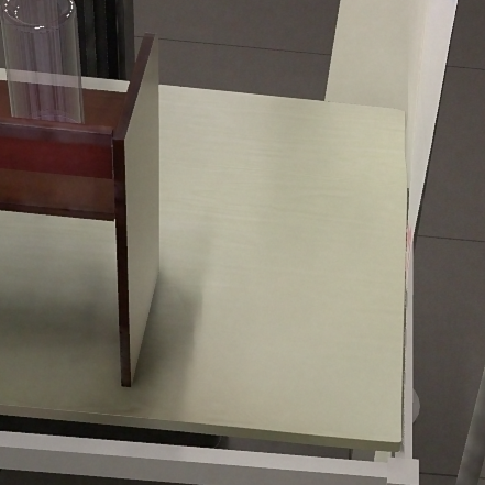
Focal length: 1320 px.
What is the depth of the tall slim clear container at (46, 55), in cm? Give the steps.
True span: about 7.1 cm
Edge pixels: (4, 59), (80, 53)
Apparent span = sqrt((80 - 4)^2 + (59 - 53)^2) = 76 px
Distance = focal length * true span / apparent span = 1320 * 7.1 / 76 = 123.3 cm
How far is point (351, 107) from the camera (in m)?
1.900
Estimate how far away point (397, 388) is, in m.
1.532
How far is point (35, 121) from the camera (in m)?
1.236
